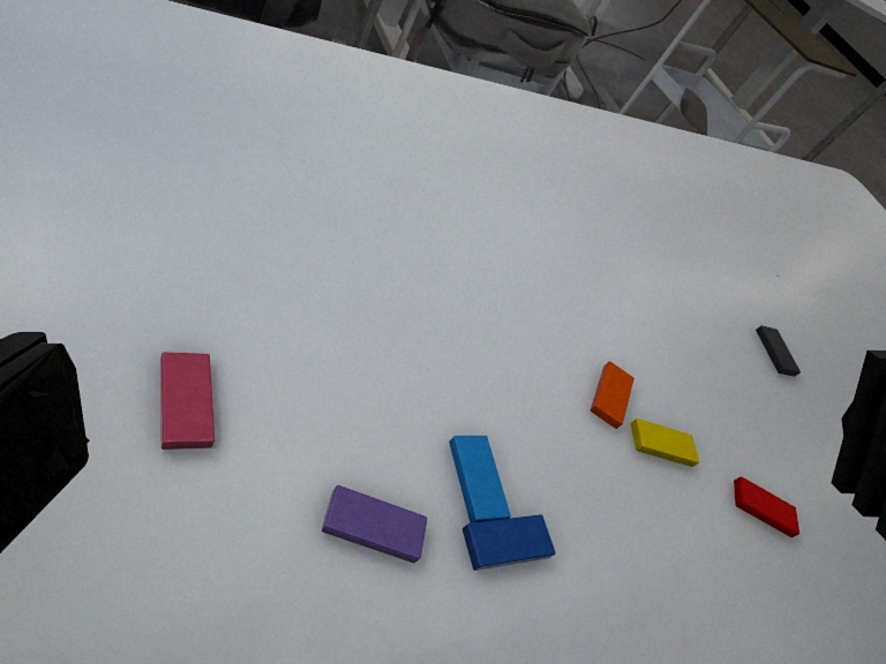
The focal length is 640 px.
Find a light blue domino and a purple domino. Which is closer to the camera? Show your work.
Light blue domino: pixel (473, 463), depth ~ 30.8 cm
Purple domino: pixel (381, 523), depth ~ 26.9 cm
Compare the depths: 26.9 < 30.8
Closer to the camera: purple domino
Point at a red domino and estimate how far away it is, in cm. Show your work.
Position in the image: (753, 505)
Edges: (733, 488), (798, 525)
Size in the image = sqrt((798 - 733)**2 + (525 - 488)**2) = 75 px
Physical size ~ 4.4 cm
Distance = focal length * physical size / size in the image = 640 * 4.4 / 75 = 37.5 cm
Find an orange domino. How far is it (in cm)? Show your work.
Position in the image: (608, 398)
Edges: (596, 389), (628, 399)
Size in the image = sqrt((628 - 596)**2 + (399 - 389)**2) = 34 px
Physical size ~ 2.1 cm
Distance = focal length * physical size / size in the image = 640 * 2.1 / 34 = 39.5 cm
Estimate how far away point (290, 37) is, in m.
0.474
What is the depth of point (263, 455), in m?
0.271
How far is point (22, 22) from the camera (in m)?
0.361
